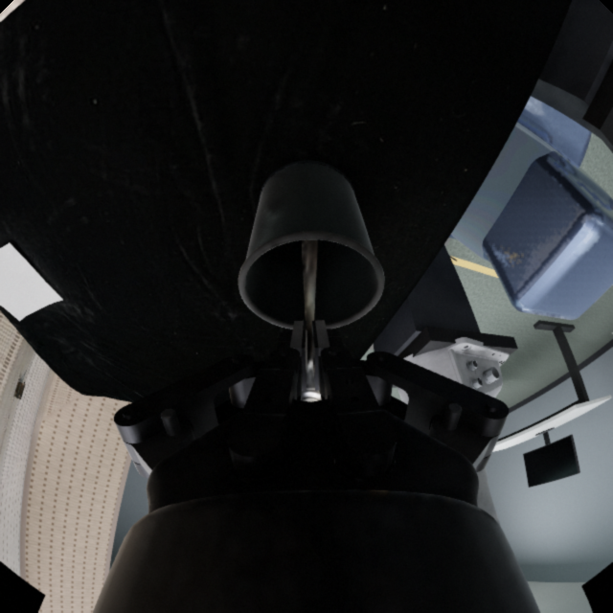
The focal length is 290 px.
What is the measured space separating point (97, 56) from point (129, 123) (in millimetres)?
64

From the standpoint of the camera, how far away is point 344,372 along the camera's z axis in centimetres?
9.3

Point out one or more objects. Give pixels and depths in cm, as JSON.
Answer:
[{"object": "white napkin", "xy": [26, 287], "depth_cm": 29.4}]

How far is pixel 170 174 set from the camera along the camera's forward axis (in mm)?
206

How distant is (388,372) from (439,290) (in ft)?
1.383

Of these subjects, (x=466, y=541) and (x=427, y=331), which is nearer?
(x=466, y=541)

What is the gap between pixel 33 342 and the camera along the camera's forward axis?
44.5 centimetres

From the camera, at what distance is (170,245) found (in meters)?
0.269

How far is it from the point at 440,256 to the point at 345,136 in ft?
1.385

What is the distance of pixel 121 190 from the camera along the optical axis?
0.694 ft

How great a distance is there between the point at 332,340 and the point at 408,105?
171mm

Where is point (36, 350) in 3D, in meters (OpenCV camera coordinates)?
(-0.628, 0.101, 0.470)

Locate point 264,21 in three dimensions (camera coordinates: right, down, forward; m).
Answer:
(-0.026, -0.176, 0.118)

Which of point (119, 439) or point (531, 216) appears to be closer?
point (531, 216)

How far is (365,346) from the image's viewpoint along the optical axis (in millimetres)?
430

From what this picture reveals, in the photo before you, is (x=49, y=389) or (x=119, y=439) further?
(x=119, y=439)

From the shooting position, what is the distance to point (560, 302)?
328mm

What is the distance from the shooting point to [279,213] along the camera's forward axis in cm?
16.4
